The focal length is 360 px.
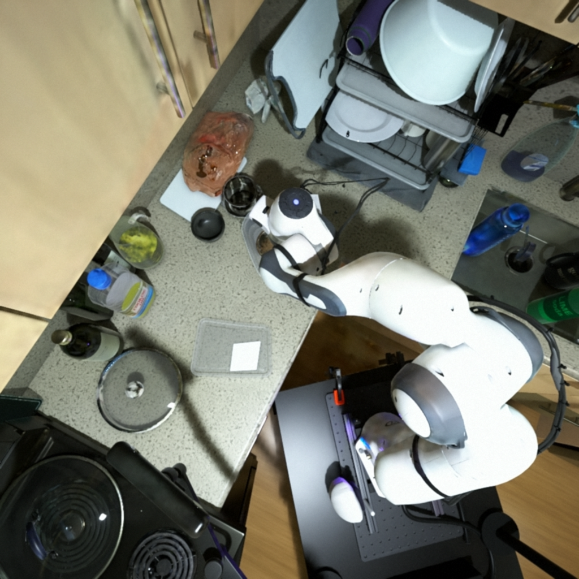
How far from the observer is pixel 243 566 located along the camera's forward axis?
1667 millimetres

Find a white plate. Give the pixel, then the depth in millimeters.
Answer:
(506,26), 825 millimeters

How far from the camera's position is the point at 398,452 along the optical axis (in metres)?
0.687

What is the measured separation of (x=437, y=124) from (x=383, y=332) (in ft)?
3.480

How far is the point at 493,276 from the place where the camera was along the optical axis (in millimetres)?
1304

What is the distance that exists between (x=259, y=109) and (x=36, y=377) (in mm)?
1076

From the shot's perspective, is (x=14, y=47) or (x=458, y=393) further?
(x=458, y=393)

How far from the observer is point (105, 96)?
382 mm

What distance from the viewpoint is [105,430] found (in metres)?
0.978

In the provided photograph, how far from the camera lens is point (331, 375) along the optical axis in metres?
1.167

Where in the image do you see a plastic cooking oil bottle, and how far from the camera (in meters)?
(136,292), 0.928 meters

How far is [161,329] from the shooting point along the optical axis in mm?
1050

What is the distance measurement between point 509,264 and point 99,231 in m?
1.384

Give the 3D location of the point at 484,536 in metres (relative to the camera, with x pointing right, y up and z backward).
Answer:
(0.551, -0.698, -1.017)

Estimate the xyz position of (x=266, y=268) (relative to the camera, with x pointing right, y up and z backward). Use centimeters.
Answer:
(-4.7, 4.2, -71.8)

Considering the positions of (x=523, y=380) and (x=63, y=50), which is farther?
(x=523, y=380)

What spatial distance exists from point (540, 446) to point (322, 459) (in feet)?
2.118

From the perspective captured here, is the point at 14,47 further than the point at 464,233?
No

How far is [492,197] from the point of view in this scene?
49.75 inches

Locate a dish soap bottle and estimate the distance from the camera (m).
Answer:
(544, 139), 1.049 m
